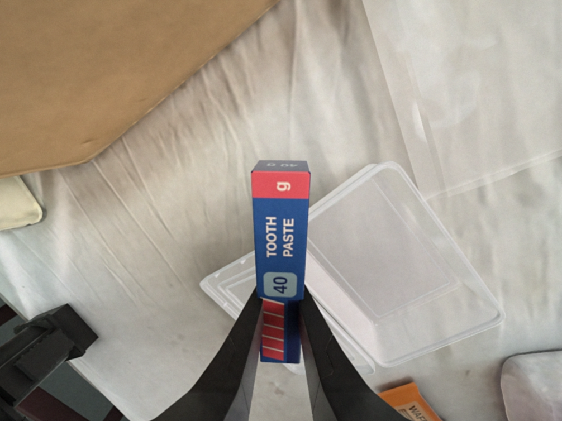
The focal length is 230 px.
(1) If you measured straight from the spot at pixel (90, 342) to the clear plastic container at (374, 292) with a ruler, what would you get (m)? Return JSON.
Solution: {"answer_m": 0.342}
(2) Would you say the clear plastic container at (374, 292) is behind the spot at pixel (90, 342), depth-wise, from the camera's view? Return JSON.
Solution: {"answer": false}
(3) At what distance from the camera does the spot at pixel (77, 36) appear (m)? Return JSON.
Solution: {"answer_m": 0.088}
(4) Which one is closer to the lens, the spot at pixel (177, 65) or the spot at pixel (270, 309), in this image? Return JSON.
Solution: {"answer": "spot at pixel (270, 309)"}
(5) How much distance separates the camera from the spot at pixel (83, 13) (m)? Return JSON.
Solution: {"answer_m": 0.080}
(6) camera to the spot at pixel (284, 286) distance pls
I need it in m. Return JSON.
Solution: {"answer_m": 0.112}
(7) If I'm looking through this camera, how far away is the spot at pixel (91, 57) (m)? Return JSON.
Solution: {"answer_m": 0.102}
